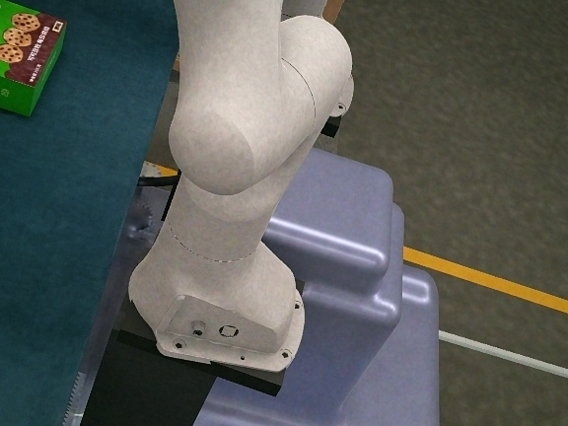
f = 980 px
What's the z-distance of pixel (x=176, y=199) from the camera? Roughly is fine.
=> 1.1 meters
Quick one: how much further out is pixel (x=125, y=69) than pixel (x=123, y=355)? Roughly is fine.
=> 0.3 meters
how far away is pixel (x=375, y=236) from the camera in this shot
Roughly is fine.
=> 1.4 meters
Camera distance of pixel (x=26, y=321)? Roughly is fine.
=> 1.1 meters
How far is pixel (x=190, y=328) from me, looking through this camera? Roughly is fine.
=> 1.2 meters
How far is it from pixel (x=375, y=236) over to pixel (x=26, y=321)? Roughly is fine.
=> 0.5 meters
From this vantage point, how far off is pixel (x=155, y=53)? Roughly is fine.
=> 1.5 meters
